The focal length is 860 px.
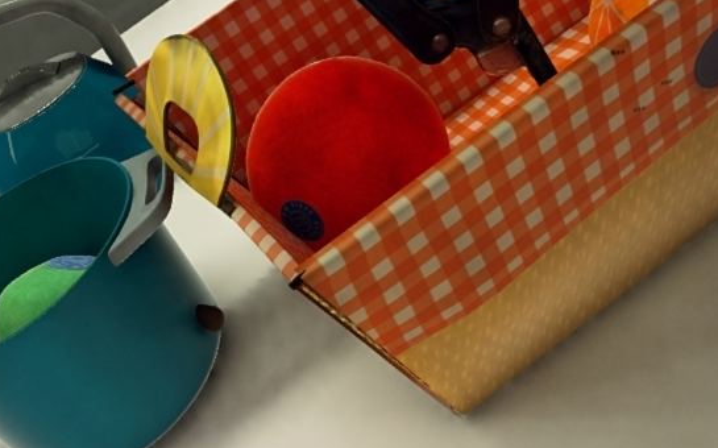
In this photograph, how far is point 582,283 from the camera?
275 mm

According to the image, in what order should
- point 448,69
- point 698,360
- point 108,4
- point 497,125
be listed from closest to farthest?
1. point 497,125
2. point 698,360
3. point 448,69
4. point 108,4

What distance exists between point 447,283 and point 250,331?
151 millimetres

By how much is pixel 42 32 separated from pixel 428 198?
1.031 m

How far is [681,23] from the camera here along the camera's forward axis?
0.753 feet

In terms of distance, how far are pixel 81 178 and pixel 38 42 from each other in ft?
2.737

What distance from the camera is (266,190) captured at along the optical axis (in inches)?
12.59

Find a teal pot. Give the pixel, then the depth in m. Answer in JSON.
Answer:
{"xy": [111, 382], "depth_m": 0.309}

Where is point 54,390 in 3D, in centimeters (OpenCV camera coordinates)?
(-10.9, 6.0, 29.9)

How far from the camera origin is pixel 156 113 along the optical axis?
0.289 m

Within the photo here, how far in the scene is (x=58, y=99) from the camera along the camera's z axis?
0.456 metres

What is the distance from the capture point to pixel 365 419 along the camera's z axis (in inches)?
11.89

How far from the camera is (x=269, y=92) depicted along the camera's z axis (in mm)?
363

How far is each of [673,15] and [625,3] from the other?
10.0 centimetres

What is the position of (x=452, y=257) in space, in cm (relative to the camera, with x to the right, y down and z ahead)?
(2.4, 0.9, 22.7)

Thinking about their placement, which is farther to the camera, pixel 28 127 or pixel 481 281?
pixel 28 127

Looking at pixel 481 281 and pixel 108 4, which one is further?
pixel 108 4

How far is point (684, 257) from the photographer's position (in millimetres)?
297
